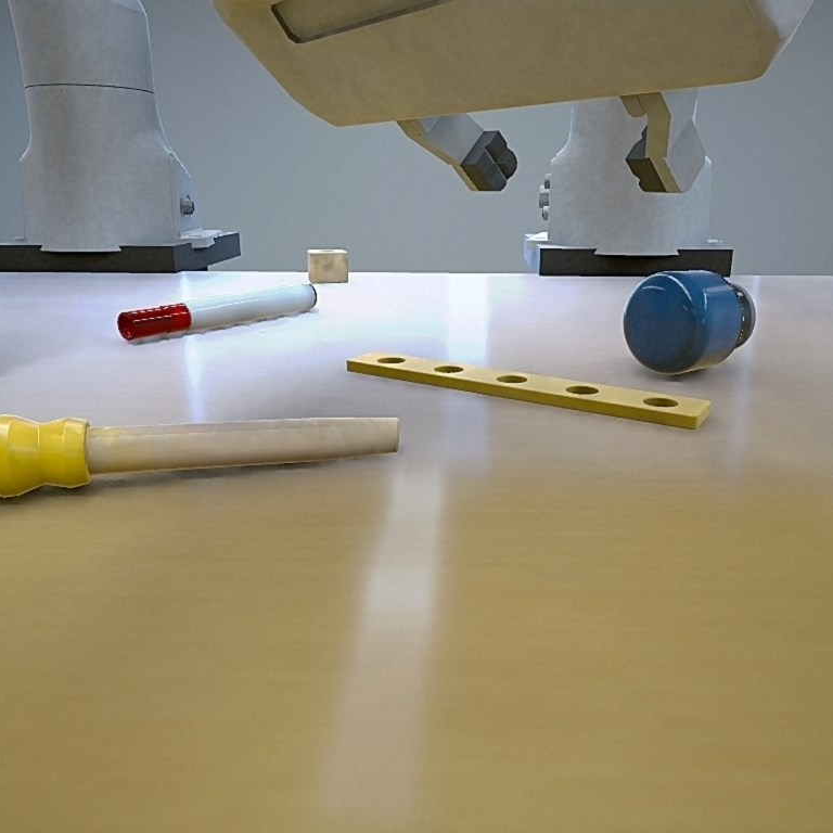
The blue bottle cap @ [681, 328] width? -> About 42 mm
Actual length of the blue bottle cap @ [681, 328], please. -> About 59 mm
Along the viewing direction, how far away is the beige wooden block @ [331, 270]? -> About 618 mm
